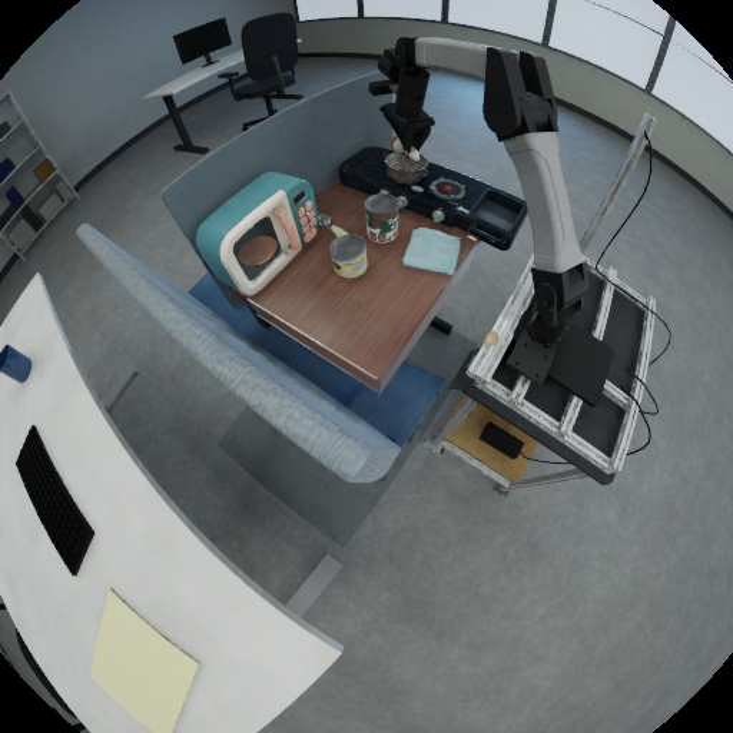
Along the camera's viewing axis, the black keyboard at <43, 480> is 16 inches out.
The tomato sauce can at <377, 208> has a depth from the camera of 23 inches.
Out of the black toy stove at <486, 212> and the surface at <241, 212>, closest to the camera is the surface at <241, 212>.
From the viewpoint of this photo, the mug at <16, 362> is 19 inches away.
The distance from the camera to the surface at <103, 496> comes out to 16 inches.
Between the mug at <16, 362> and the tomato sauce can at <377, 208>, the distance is 39 inches.
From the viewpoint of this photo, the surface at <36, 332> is 23 inches away.
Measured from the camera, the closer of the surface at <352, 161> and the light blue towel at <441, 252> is the light blue towel at <441, 252>.
